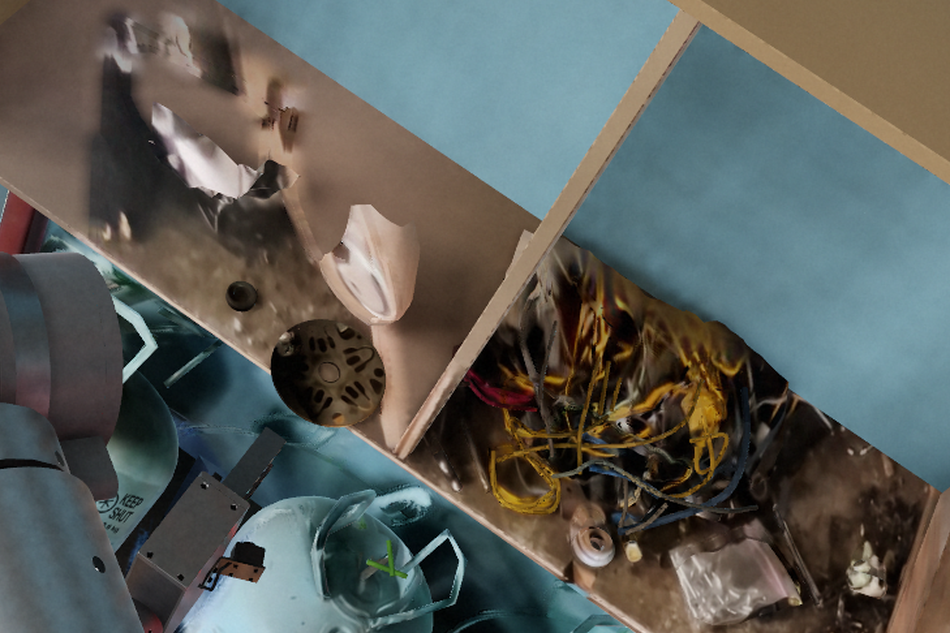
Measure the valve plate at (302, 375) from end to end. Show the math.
Physical size ~ 10.3 cm
Endpoints: (271, 373), (385, 373)
Size in the image = 385 - 271 = 114 px
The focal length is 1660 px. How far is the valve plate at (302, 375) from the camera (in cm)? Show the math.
Depth = focal length * physical size / size in the image = 1660 * 10.3 / 114 = 150.0 cm
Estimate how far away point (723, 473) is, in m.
1.492
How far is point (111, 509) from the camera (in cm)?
185.1
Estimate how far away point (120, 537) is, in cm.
189.6
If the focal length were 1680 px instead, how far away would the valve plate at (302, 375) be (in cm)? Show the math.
Depth = focal length * physical size / size in the image = 1680 * 10.3 / 114 = 151.8 cm
